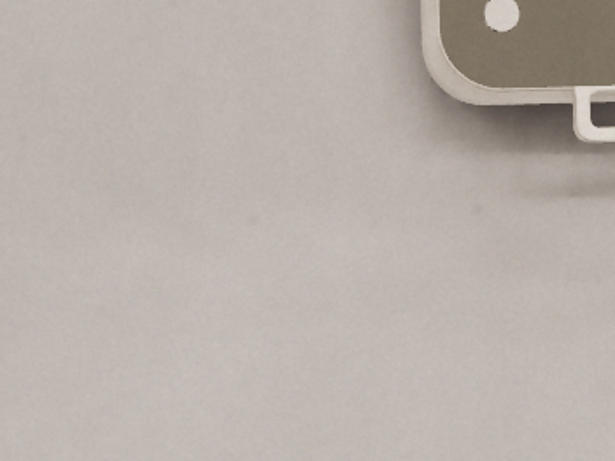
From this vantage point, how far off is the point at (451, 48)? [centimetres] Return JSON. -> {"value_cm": 20}
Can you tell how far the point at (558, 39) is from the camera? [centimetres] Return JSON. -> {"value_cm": 20}
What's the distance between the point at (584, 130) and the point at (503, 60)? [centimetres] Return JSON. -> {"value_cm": 2}
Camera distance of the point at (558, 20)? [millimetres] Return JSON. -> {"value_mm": 196}
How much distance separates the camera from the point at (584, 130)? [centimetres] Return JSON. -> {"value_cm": 20}
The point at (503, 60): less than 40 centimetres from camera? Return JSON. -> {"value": true}
